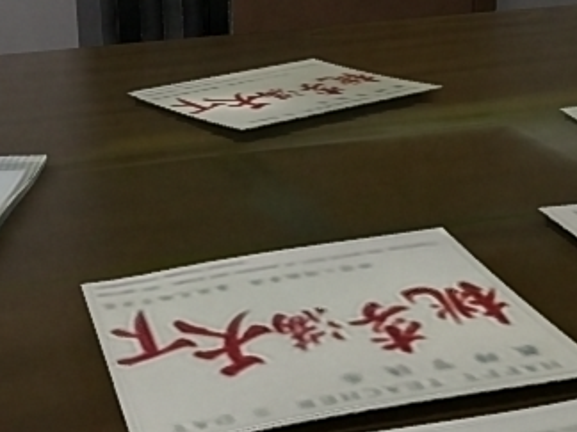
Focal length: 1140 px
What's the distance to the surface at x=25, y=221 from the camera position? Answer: 36.5 cm
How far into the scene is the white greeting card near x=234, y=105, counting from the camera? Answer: 48.5 cm
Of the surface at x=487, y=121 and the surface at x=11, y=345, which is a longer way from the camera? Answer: The surface at x=487, y=121
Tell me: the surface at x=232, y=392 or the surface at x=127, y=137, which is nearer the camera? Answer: The surface at x=232, y=392
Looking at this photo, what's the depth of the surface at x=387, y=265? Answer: 31.8 cm
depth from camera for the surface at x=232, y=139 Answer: 45.0 cm
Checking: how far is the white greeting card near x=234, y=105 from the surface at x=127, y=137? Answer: 5.4 cm
